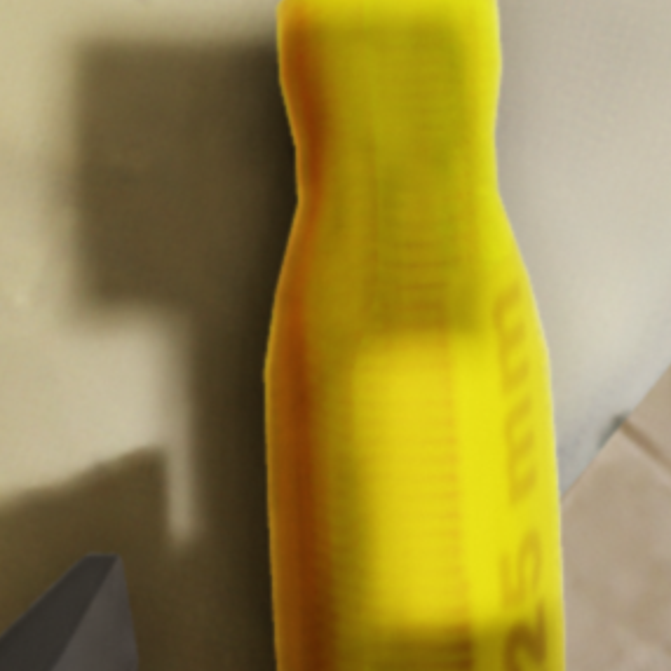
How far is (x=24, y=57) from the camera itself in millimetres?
153

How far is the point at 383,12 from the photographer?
12.4cm

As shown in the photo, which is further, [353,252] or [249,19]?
[249,19]

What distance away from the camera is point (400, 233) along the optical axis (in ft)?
0.407

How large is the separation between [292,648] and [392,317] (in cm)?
3.4

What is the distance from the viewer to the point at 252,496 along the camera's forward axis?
0.151 metres

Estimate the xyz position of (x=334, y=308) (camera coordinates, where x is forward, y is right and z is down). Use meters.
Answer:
(0.124, 0.000, -0.003)

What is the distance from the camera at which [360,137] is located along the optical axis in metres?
0.126

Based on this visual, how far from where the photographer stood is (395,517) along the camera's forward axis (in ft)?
0.398

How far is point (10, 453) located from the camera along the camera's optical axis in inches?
6.00

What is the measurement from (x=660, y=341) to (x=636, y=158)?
22mm

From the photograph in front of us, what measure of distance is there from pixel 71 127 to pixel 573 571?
28.84 inches

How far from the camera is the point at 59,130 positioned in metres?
0.152

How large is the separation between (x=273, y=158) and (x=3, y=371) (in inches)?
1.56

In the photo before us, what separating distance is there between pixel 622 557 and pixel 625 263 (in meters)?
0.720

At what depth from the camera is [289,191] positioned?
0.150 metres

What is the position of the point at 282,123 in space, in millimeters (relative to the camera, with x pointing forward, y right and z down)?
(150, -6, -25)

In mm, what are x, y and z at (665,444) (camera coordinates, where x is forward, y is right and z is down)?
(837, 214, 70)
